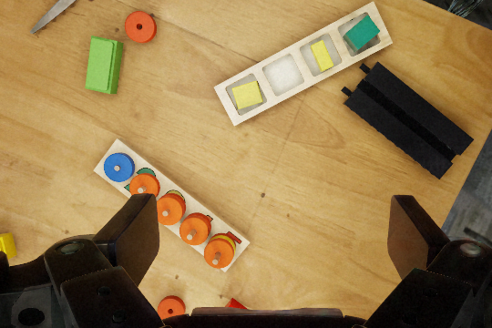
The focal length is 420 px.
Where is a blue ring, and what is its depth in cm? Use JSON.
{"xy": [124, 170], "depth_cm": 52.7}
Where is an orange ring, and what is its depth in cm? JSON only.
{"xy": [198, 226], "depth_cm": 52.4}
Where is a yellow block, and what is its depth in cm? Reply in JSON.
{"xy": [326, 62], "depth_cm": 49.0}
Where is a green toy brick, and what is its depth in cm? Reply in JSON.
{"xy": [107, 69], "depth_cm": 50.6}
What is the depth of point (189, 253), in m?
0.565
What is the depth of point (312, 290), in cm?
56.7
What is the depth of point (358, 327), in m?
0.066
